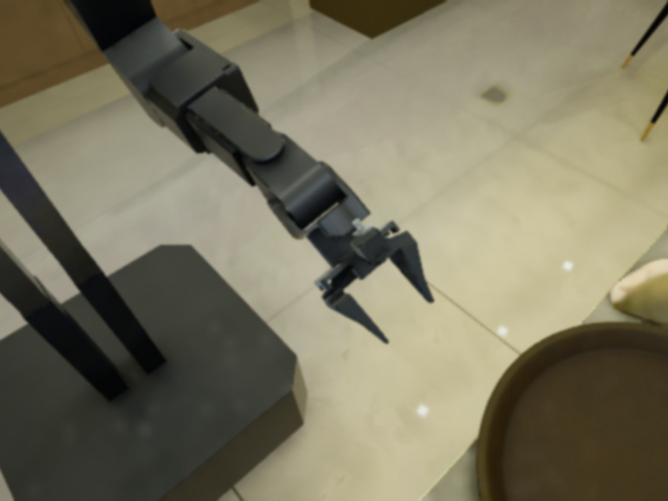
Operator: Depth of the spot at (x=48, y=455) from the viewer, in mm? Number only.
Robot: 1128
Operator: is the spot at (x=148, y=454) closer than 3000 mm to the camera
Write 1 for yes and 0 for no.
Robot: 1
Operator: hey which is further back, the spot at (x=31, y=373) or the spot at (x=93, y=500)
Robot: spot at (x=31, y=373)
Operator: Give the depth of the spot at (x=258, y=382) relative to the camera. In mm, please. Number only.
Robot: 1190
Operator: Say whether the spot at (x=512, y=457) sits closer to the lens than the spot at (x=192, y=402) does. Write 1 for yes and 0 for no.
Robot: 1
Operator: What distance is there between the spot at (x=93, y=500) and the spot at (x=148, y=454), in mm? Number only.
Robot: 122
